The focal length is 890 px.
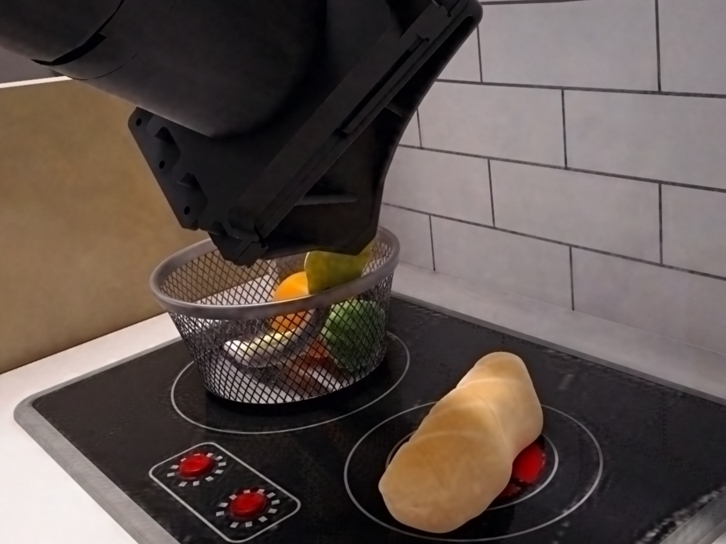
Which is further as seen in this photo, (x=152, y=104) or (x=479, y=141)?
(x=479, y=141)

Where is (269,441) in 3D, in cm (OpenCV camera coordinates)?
(-3.6, 6.6, 34.8)

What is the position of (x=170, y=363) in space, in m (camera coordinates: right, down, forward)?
(-0.092, 0.044, 0.428)

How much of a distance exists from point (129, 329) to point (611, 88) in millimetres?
279

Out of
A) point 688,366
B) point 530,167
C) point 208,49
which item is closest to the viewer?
point 208,49

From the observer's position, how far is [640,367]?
1.225 ft

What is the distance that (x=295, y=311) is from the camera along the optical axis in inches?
13.36

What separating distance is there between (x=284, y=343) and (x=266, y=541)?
100 mm

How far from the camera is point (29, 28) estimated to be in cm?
18.4

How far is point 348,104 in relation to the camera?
22.9cm

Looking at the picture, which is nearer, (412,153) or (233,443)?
(233,443)

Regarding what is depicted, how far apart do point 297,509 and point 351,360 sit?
8.0 centimetres

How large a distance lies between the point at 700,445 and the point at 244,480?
16.1cm

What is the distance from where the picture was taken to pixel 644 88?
0.365m

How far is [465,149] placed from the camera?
458mm

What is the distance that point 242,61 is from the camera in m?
0.214

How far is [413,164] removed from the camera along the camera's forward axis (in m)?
0.495
